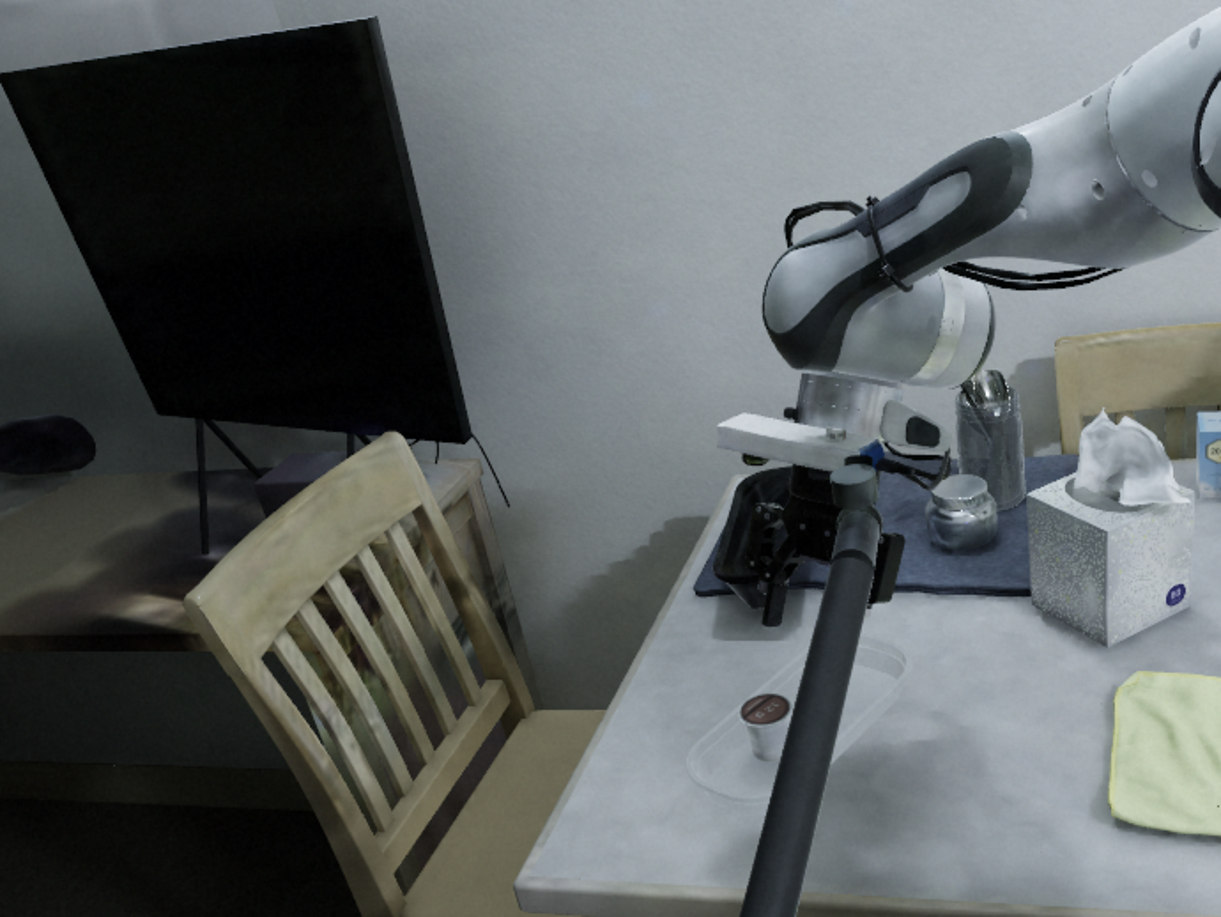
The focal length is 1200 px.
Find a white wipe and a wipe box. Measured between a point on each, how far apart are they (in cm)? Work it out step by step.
White wipe: at (1103, 450), depth ≈ 115.4 cm
Wipe box: at (1131, 576), depth ≈ 113.6 cm
Difference across the image ≈ 12.2 cm
Depth difference = 115.4 − 113.6 = 1.8 cm
Total distance = √(difference across the image² + depth difference²) = √(12.2² + 1.8²) = 12.3 cm
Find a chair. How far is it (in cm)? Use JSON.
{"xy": [376, 491], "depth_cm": 152.1}
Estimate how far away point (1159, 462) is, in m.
1.113
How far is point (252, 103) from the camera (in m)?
1.422
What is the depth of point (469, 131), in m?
1.613
